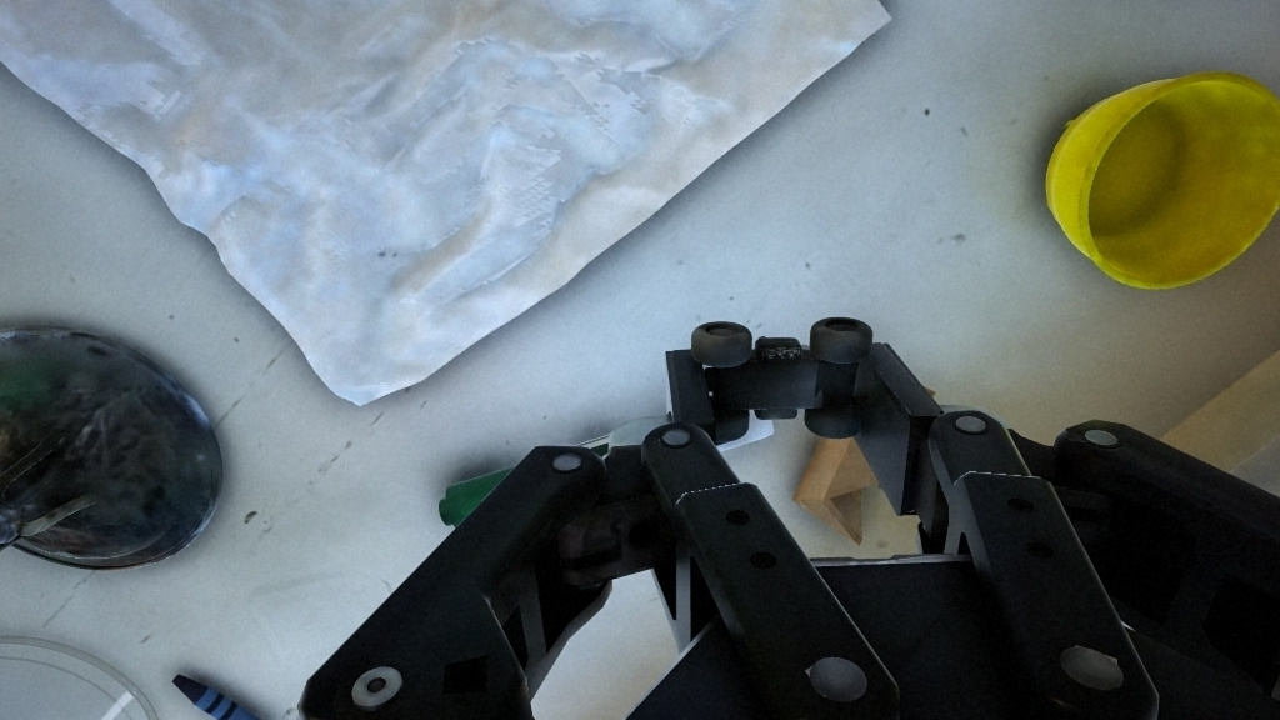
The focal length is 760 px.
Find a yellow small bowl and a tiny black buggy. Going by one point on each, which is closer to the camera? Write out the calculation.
Yellow small bowl: at (1131, 170), depth ≈ 24.5 cm
Tiny black buggy: at (770, 376), depth ≈ 16.2 cm
Compare the depths: 16.2 < 24.5
Closer to the camera: tiny black buggy
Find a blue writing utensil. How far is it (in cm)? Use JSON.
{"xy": [206, 704], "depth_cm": 30.3}
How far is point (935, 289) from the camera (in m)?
0.261
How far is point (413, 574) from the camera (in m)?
0.097
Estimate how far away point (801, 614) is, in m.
0.082
